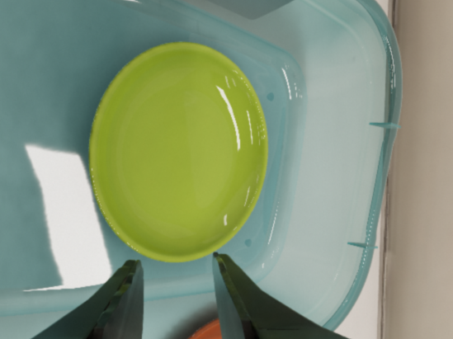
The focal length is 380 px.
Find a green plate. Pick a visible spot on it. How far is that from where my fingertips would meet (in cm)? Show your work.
Where the fingertips would meet: at (177, 247), depth ≈ 13.4 cm
Green plate: at (180, 148), depth ≈ 27.4 cm
Forward = object depth − fingertip depth = 27.4 − 13.4 = 14.0 cm
Right of the fingertips ≈ -0.2 cm
Down from the fingertips ≈ -5.6 cm
Distance = √(forward² + right² + down²) = √(14.0² + (-0.2)² + (-5.6)²) = 15.1 cm
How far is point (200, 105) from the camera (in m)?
0.28
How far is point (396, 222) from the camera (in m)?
0.51
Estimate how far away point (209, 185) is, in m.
0.30
